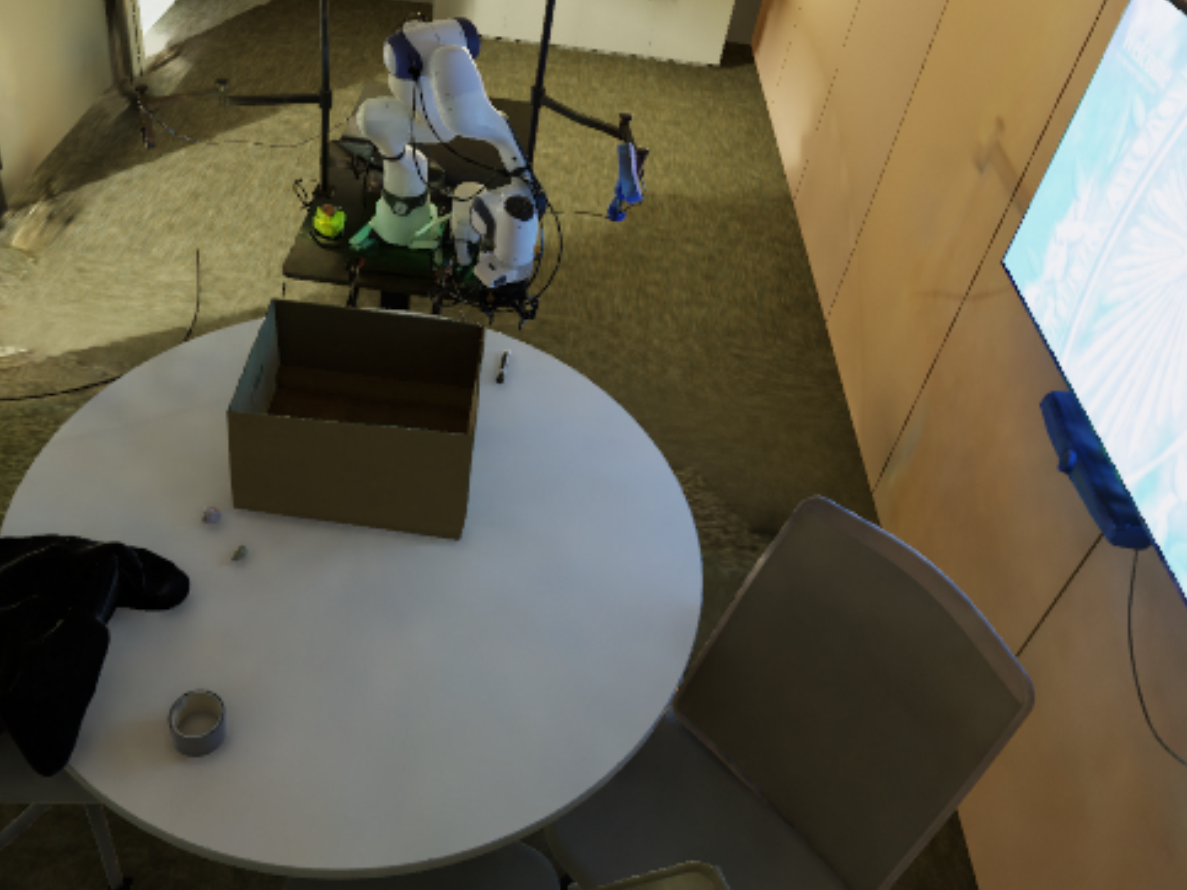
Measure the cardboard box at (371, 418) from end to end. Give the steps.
True size ≈ 50.6 cm
Opposite edges: (231, 401), (476, 432)
Size in the image = √((476 − 231)² + (432 − 401)²) = 247 px
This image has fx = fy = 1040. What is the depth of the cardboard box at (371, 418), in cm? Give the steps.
Depth = focal length × true size ÷ size in the image = 1040 × 50.6 ÷ 247 = 213.1 cm
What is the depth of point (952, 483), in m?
2.754
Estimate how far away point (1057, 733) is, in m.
2.128
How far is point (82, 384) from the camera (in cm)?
336.0
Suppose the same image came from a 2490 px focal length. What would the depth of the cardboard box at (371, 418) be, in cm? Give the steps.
Depth = focal length × true size ÷ size in the image = 2490 × 50.6 ÷ 247 = 510.1 cm
